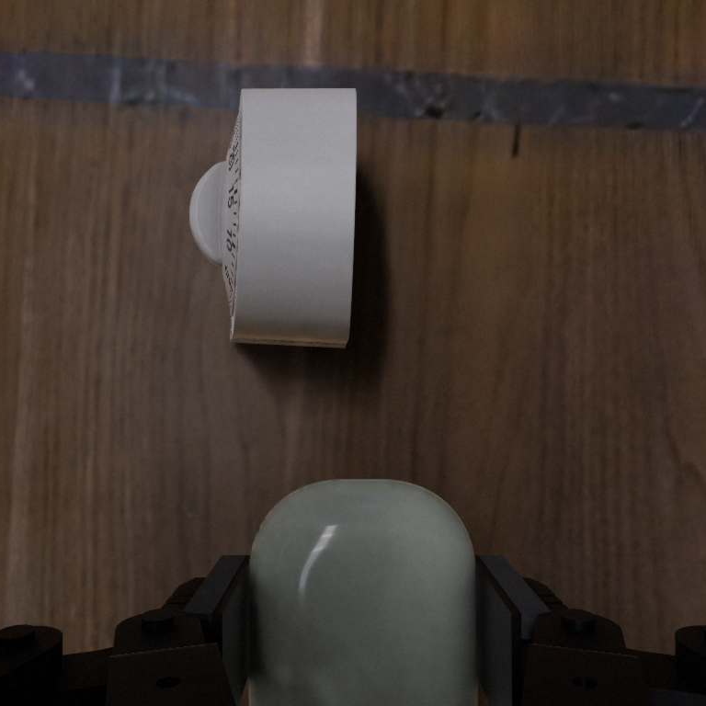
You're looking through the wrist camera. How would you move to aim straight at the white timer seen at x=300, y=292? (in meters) left by 0.016 and up by 0.072
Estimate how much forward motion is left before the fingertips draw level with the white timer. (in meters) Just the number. 0.048
